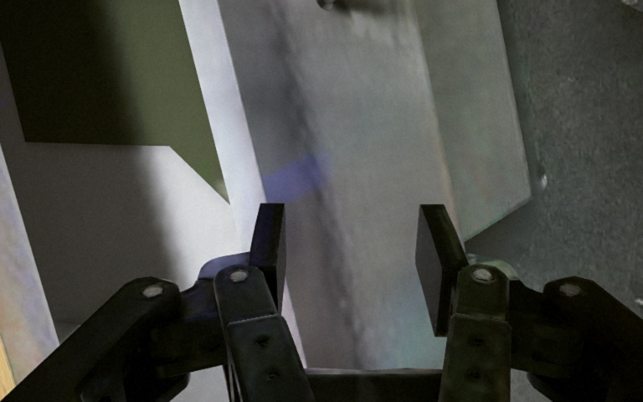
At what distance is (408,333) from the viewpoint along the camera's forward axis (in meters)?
0.26

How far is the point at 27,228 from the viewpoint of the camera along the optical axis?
61.3 cm

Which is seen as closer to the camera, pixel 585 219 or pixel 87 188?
pixel 87 188

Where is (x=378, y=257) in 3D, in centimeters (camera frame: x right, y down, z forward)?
(2.4, 2.4, 25.0)

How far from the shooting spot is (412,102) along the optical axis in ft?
0.92

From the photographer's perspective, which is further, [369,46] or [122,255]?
[122,255]

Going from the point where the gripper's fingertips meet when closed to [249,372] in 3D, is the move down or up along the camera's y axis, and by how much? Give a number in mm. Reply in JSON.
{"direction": "down", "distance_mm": 21}

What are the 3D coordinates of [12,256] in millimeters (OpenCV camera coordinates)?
(-171, 31, 329)

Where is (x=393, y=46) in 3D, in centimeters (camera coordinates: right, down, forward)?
(3.3, -7.1, 27.2)

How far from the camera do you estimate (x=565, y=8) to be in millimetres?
925

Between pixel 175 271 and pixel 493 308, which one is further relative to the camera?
pixel 175 271

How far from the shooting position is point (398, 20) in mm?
278

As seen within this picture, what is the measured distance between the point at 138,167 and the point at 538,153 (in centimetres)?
75.3

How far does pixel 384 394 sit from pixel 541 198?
0.98 meters

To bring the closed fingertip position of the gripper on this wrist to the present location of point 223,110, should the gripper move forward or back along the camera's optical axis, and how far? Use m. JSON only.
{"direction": "forward", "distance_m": 0.022}

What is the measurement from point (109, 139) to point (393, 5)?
0.28 metres

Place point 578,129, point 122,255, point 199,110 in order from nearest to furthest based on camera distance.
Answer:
point 199,110, point 122,255, point 578,129

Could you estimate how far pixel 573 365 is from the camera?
136 millimetres

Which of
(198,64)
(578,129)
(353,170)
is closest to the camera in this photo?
(198,64)

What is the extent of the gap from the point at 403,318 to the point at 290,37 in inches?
5.03

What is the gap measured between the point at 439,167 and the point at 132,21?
0.802ft

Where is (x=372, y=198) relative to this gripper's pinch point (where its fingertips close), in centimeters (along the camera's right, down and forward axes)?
(1.2, -1.0, 6.5)

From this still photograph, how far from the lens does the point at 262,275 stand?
13.9 cm

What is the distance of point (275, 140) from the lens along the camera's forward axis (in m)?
0.21

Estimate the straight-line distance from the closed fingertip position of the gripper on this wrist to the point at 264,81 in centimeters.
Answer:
6.4

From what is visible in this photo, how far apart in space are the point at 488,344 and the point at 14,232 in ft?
0.98

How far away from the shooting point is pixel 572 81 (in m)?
0.94
